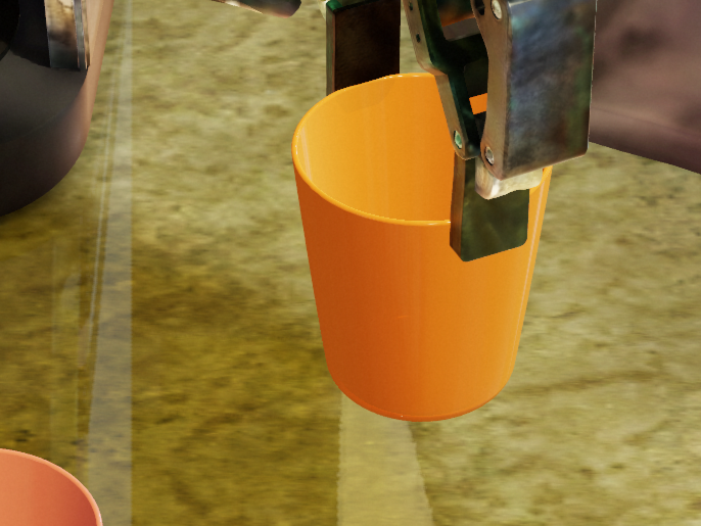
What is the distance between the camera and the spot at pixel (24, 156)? Depth: 1345 mm.
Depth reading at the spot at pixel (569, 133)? 990 mm, roughly.
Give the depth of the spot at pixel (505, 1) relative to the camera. About 958 mm.
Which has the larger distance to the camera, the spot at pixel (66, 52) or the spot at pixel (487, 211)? The spot at pixel (66, 52) sits farther back.
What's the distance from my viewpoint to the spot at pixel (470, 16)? I'd say 1016 mm.
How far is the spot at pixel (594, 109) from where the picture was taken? About 1390 mm.
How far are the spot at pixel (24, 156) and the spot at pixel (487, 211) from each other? Approximately 352 mm.
